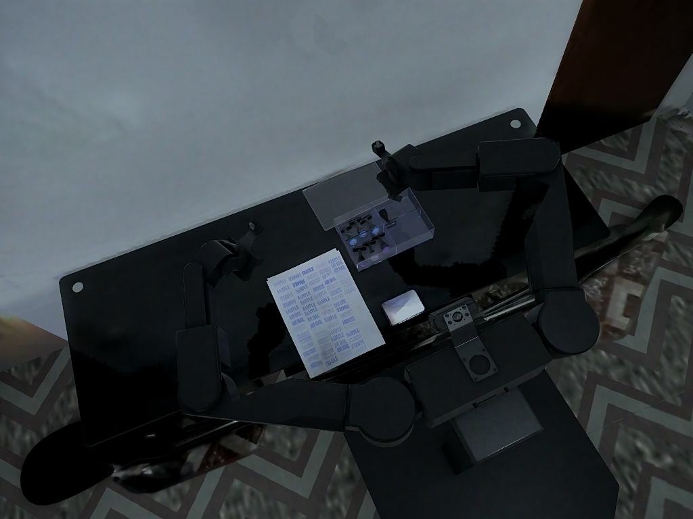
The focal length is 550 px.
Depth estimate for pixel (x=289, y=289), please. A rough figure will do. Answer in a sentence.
In this image, the depth of pixel (x=289, y=289) is roughly 1.5 meters.
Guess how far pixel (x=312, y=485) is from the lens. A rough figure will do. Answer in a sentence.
Pixel (x=312, y=485) lies at roughly 1.7 meters from the camera.
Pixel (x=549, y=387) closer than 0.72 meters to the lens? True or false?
False.
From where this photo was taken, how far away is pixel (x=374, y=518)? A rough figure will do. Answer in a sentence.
From the look of it, pixel (x=374, y=518) is 1.7 meters from the camera.
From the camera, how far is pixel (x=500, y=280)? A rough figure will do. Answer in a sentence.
From where the picture was taken, pixel (x=500, y=280) is about 1.5 meters away.
